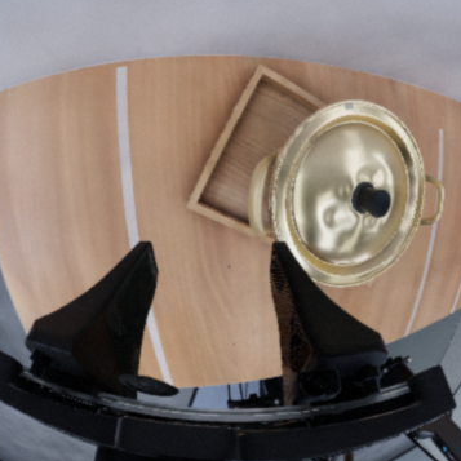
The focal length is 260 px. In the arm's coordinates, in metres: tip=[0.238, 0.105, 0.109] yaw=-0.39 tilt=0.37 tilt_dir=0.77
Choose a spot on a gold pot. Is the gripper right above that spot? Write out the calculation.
Gold pot: pixel (256, 193)
Where the gripper would land: (204, 202)
Error right in the image: about 0.031 m
Error up in the image: about 0.024 m
Image right, in the arm's axes = (cos(yaw), sin(yaw)) = (cos(-0.39), sin(-0.39)) = (0.925, -0.380)
Image up, in the arm's axes = (-sin(yaw), cos(yaw)) = (0.380, 0.925)
Move = error right * image right + error up * image up = 0.031 * (0.925, -0.380) + 0.024 * (0.380, 0.925) = (0.038, 0.010) m
Goal = tip + move = (0.238, 0.105) + (0.038, 0.010) = (0.276, 0.115) m
Length of the move = sqrt(0.038^2 + 0.010^2) = 0.039 m
Lined up (within 0.02 m)? 0.039 >= 0.02, so no
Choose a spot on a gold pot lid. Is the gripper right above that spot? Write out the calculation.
Gold pot lid: pixel (326, 221)
Where the gripper would land: (204, 202)
Error right in the image: about 0.096 m
Error up in the image: about -0.004 m
Image right, in the arm's axes = (cos(yaw), sin(yaw)) = (cos(-0.39), sin(-0.39)) = (0.925, -0.380)
Image up, in the arm's axes = (-sin(yaw), cos(yaw)) = (0.380, 0.925)
Move = error right * image right + error up * image up = 0.096 * (0.925, -0.380) + (-0.004) * (0.380, 0.925) = (0.087, -0.040) m
Goal = tip + move = (0.238, 0.105) + (0.087, -0.040) = (0.325, 0.065) m
Length of the move = sqrt(0.087^2 + (-0.040)^2) = 0.096 m
Lined up (within 0.02 m)? 0.096 >= 0.02, so no
